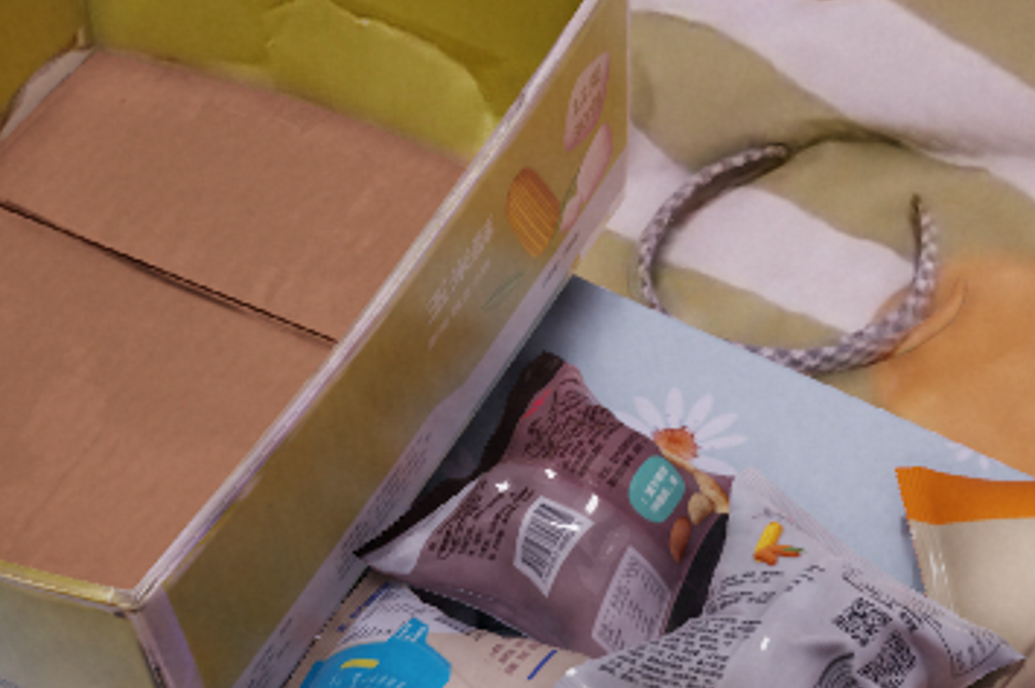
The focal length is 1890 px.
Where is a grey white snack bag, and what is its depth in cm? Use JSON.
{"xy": [809, 648], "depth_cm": 57.3}
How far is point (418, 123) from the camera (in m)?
0.76
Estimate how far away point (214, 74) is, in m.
0.78
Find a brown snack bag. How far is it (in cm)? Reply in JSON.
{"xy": [561, 499], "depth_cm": 62.8}
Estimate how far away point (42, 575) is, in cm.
52.8
